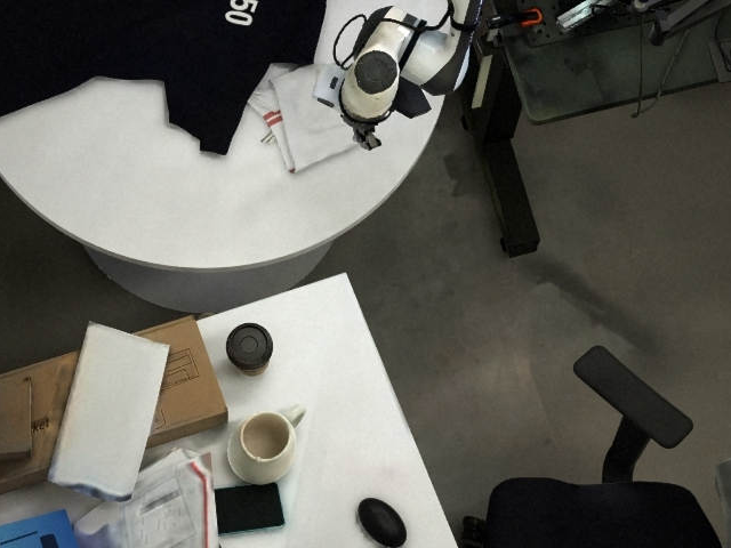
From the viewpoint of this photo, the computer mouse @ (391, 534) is 4.0 m away.
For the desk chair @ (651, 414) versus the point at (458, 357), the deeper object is the point at (458, 357).
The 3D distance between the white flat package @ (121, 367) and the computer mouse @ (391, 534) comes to 0.5 m.
